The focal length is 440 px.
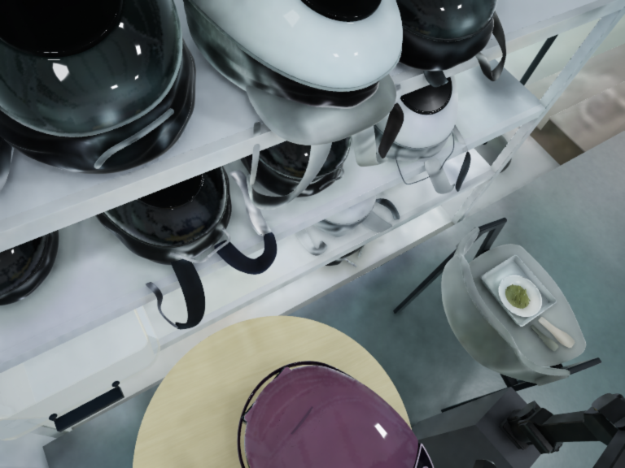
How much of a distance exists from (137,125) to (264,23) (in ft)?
0.83

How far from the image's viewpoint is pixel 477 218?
2.22m

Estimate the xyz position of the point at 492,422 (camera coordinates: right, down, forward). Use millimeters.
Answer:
(425, 446, 1038)

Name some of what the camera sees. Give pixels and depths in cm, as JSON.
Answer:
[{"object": "black rounded container", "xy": [159, 236], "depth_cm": 102.7}, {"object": "chair", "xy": [469, 306], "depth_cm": 116.3}, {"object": "white rounded container", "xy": [308, 50], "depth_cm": 69.3}]

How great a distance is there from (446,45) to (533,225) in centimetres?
161.1

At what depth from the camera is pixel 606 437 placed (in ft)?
2.28

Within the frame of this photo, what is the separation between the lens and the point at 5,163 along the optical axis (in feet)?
2.25

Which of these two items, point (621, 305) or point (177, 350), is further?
point (621, 305)

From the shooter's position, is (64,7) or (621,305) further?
(621,305)

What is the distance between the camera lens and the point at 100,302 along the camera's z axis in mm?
1059

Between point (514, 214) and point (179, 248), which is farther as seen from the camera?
point (514, 214)

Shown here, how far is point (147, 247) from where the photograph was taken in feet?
3.50

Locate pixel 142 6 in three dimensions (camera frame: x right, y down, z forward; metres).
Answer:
(-0.240, -0.322, 0.620)

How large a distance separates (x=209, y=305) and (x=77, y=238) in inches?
19.31

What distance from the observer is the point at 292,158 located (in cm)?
112.3

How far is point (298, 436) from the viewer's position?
2.466ft

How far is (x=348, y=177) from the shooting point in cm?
132.6

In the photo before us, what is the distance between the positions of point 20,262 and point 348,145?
831 millimetres
